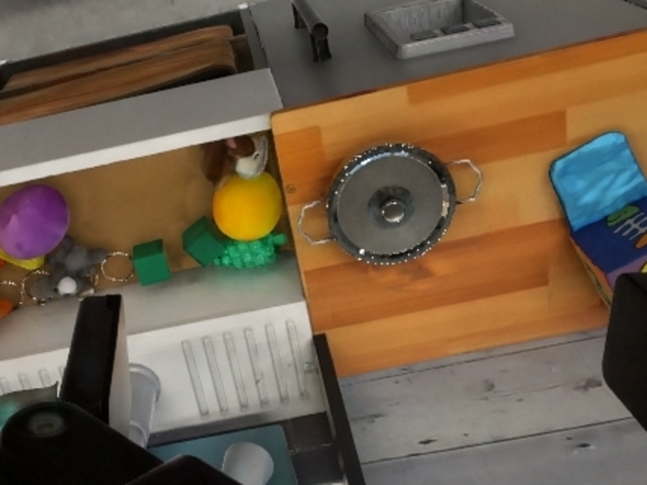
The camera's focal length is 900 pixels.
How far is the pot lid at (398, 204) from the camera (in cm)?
69.1
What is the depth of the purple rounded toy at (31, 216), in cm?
78.0
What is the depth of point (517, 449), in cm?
67.0
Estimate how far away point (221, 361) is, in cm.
78.4
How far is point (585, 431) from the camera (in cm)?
67.2
